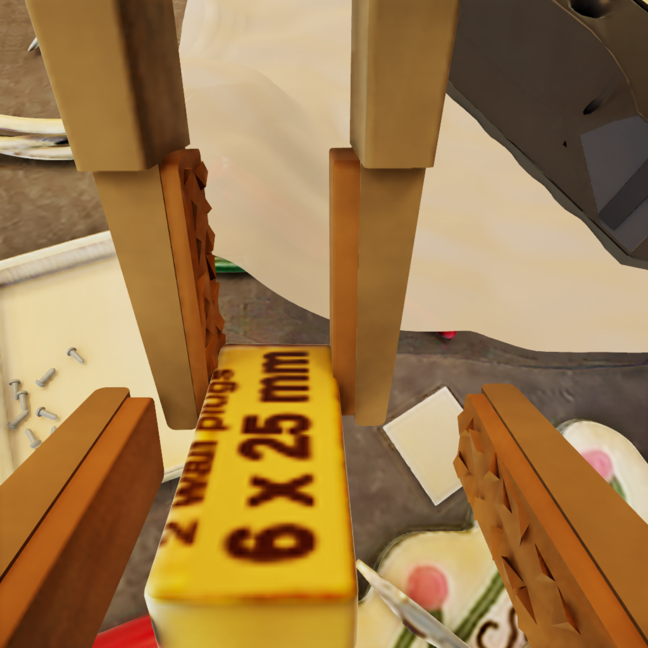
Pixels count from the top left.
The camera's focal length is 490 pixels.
how much to move the arm left or right and up or down so it lines up with the point at [24, 121]
a: 5.4 inches left, 1.6 inches up
b: 5.4 inches right, 1.6 inches up
c: 5.4 inches right, 1.6 inches down
d: 5.4 inches left, 1.6 inches down
Answer:
a: 5.4 inches left, 1.6 inches up
distance from camera to the point at [24, 121]?
a: 4.5 inches
b: 9.4 inches
c: 6.5 inches
Answer:
b: 9.4 inches
fingertips to the point at [187, 131], full move in tool frame pls
a: 0.6 inches left, 1.4 inches up, 0.7 inches forward
b: 0.6 inches left, 1.4 inches down, 0.7 inches forward
Answer:
a: 0.6 inches left, 1.4 inches up, 0.7 inches forward
